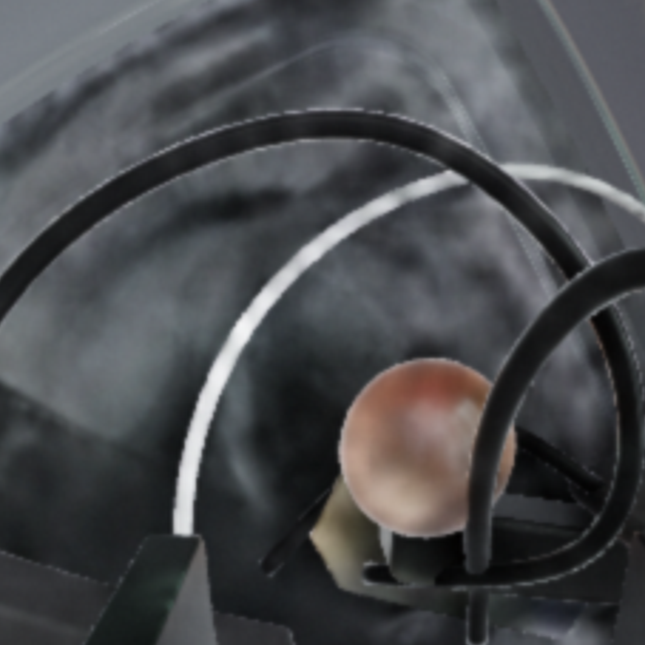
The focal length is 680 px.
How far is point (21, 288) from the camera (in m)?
0.100
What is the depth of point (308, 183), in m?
0.150
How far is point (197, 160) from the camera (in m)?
0.104
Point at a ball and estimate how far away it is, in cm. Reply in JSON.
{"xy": [387, 453], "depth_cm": 11.4}
